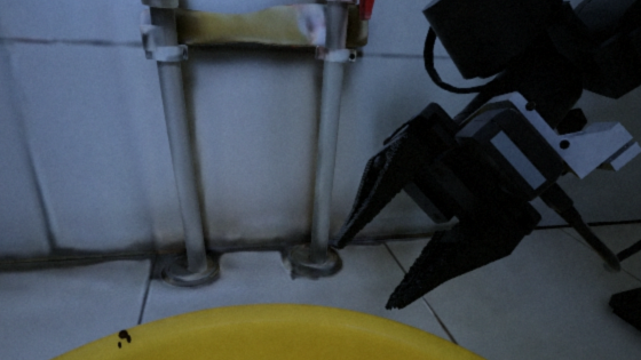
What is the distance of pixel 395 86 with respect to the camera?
1.562ft

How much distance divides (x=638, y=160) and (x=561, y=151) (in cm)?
57.2

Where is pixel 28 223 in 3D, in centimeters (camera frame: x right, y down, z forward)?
(-32.7, 4.9, 44.1)

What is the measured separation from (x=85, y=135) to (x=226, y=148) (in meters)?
0.145

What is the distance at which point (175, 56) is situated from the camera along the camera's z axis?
1.149 feet

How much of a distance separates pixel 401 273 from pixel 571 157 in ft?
1.063

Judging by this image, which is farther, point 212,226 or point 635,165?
point 635,165

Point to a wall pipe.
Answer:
[160, 1]

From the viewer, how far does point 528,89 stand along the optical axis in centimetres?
26.6

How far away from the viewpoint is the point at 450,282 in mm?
470

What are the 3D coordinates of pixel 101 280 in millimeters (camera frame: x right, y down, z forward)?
(-242, 112, 433)

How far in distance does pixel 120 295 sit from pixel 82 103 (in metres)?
0.203

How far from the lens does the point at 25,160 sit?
1.367ft

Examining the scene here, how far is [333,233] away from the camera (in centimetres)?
53.7

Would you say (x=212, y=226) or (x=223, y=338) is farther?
(x=212, y=226)

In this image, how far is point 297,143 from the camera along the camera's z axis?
47.6 cm

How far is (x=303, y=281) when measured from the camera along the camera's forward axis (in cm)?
45.4
